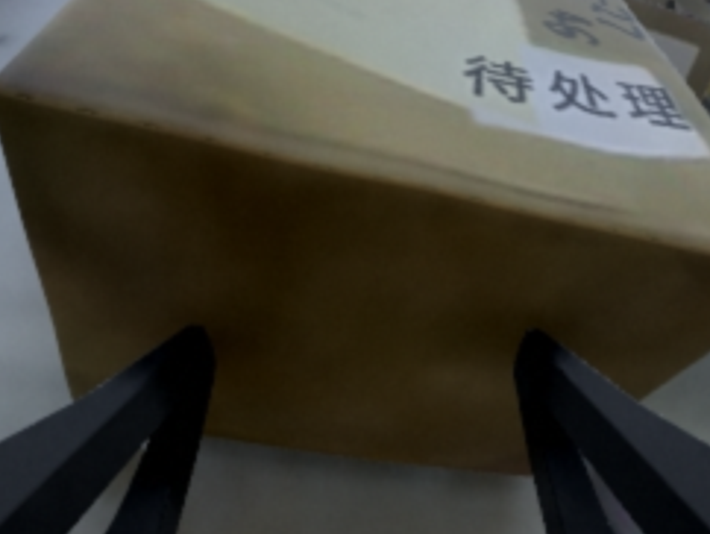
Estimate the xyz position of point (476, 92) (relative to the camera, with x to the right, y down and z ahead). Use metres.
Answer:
(0.025, -0.036, 0.100)

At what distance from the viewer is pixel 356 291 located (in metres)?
0.10

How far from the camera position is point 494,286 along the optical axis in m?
0.10

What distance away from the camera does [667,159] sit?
10.2 cm

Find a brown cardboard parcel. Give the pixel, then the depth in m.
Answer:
(453, 136), 0.087 m

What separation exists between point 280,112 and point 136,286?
45 millimetres

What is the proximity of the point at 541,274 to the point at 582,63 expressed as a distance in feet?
0.21

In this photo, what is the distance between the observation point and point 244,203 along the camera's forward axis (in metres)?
0.08

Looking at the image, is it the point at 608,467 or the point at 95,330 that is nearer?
the point at 608,467

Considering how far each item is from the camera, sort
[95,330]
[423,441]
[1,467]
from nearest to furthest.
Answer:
[1,467] → [95,330] → [423,441]

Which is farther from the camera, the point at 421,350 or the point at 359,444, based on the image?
the point at 359,444

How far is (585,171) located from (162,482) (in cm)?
9.3

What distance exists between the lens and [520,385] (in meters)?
0.11

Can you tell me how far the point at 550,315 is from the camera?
0.10 m

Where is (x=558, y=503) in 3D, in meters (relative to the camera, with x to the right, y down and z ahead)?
(0.035, 0.039, 0.097)

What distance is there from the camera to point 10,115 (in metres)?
0.07

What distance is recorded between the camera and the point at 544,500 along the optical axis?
103mm

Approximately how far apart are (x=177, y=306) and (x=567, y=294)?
0.07m
